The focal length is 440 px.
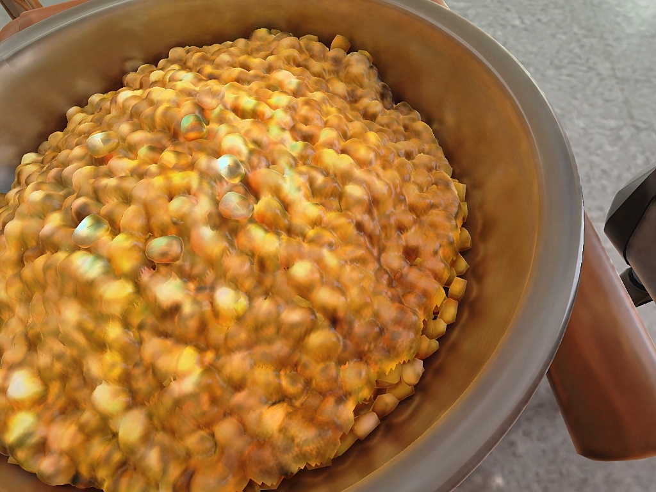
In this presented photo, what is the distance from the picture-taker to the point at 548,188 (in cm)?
12.3

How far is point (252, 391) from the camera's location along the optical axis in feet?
0.428

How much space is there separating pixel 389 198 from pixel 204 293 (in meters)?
0.070

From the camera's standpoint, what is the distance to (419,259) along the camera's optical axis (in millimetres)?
156

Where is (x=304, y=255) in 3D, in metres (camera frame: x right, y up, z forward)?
(-0.007, -0.003, 0.137)

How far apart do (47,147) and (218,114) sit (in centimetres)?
9.5

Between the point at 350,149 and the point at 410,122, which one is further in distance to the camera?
the point at 410,122

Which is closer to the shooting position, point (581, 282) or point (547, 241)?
point (547, 241)

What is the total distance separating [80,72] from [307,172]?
13.2 cm

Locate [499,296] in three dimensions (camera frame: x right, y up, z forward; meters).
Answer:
(0.055, -0.016, 0.141)

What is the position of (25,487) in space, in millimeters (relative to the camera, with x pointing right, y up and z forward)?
(-85, -68, 125)

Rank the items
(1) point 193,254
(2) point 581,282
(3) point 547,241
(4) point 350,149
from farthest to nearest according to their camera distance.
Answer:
(2) point 581,282 > (4) point 350,149 > (1) point 193,254 > (3) point 547,241

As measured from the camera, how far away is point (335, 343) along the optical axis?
0.439 ft

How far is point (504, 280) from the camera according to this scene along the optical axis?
143 millimetres

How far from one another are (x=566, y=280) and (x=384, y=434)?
0.069 m

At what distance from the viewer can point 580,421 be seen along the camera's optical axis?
0.183 m

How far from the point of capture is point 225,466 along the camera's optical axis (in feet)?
0.400

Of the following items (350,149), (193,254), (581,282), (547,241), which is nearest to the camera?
(547,241)

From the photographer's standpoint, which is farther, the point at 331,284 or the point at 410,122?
the point at 410,122

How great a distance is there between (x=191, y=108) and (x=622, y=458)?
8.19 inches

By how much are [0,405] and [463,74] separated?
192 mm

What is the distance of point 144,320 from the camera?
133mm

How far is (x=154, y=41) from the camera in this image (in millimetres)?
213
